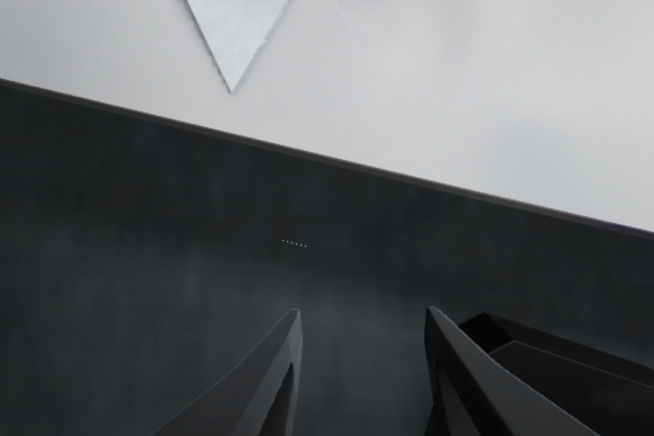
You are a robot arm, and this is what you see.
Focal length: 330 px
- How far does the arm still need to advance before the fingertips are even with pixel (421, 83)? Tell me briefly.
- About 246 mm.
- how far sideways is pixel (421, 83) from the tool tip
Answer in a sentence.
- My estimate is 61 mm to the right.
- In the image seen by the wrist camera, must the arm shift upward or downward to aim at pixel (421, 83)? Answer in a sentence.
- The gripper should go up.
